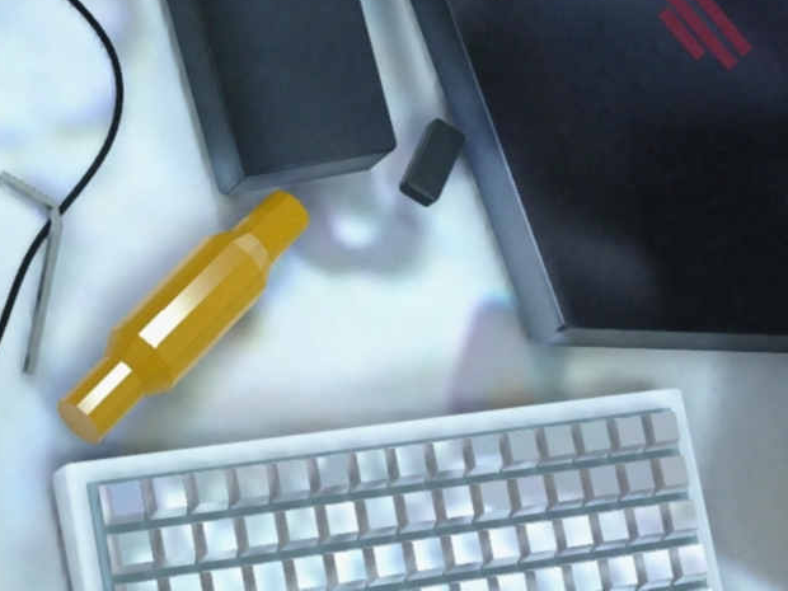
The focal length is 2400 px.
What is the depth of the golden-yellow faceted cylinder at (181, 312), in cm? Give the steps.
True span ≈ 3.6 cm
Endpoints: (155, 285), (213, 344)
Span in pixels = sqrt((213 - 155)^2 + (344 - 285)^2) = 83 px
Depth = focal length * true span / span in pixels = 2400 * 3.6 / 83 = 104.1 cm
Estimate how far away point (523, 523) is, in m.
1.072
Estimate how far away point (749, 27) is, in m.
1.193
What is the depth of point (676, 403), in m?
1.124
